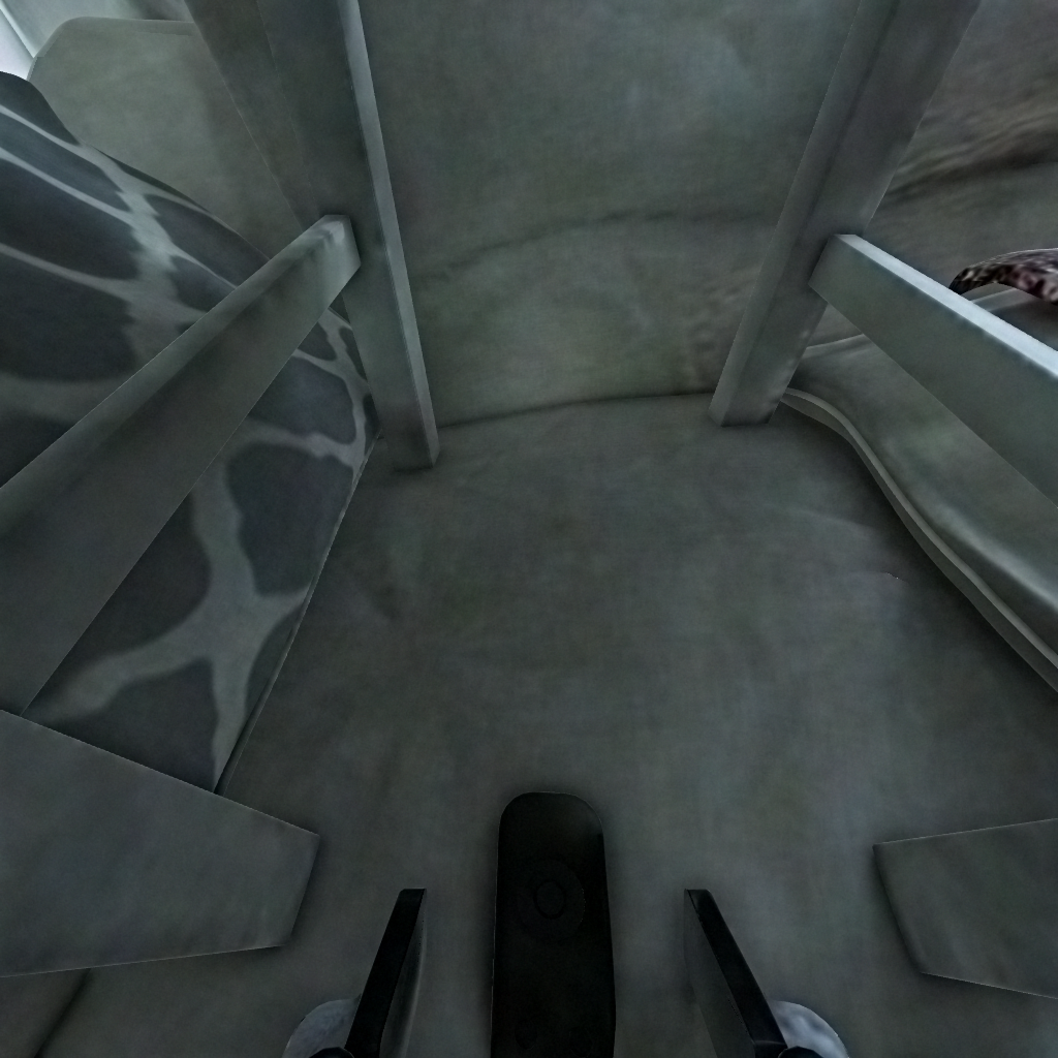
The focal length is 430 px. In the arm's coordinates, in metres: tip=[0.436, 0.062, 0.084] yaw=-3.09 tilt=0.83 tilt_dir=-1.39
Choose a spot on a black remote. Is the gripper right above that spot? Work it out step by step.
Black remote: at (559, 832)
Going straight down, the gripper lands at: (554, 897)
Offset right in the image ≈ 0.003 m
Offset up in the image ≈ 0.016 m
Image right, in the arm's axes = (cos(yaw), sin(yaw)) = (cos(-3.09), sin(-3.09)) = (-0.999, -0.052)
Image up, in the arm's axes = (-sin(yaw), cos(yaw)) = (0.052, -0.999)
Move = offset right · image right + offset up · image up = 0.003 · (-0.999, -0.052) + 0.016 · (0.052, -0.999) = (-0.002, -0.016) m
Target = tip + move = (0.436, 0.062) + (-0.002, -0.016) = (0.434, 0.046) m
Distance to move = √((-0.002)² + (-0.016)²) = 0.016 m
Lined up (within 0.02 m)? 0.016 < 0.02, so yes
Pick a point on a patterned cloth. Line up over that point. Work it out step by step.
Patterned cloth: at (1026, 274)
Going straight down, the gripper lands at: (554, 897)
Offset right in the image ≈ 0.230 m
Offset up in the image ≈ 0.198 m
Image right, in the arm's axes = (cos(yaw), sin(yaw)) = (cos(-3.09), sin(-3.09)) = (-0.999, -0.052)
Image up, in the arm's axes = (-sin(yaw), cos(yaw)) = (0.052, -0.999)
Move = offset right · image right + offset up · image up = 0.230 · (-0.999, -0.052) + 0.198 · (0.052, -0.999) = (-0.219, -0.210) m
Target = tip + move = (0.436, 0.062) + (-0.219, -0.210) = (0.217, -0.148) m
Distance to move = √((-0.219)² + (-0.210)²) = 0.303 m
Lined up before the move (within 0.02 m)? 0.303 ≥ 0.02, so no
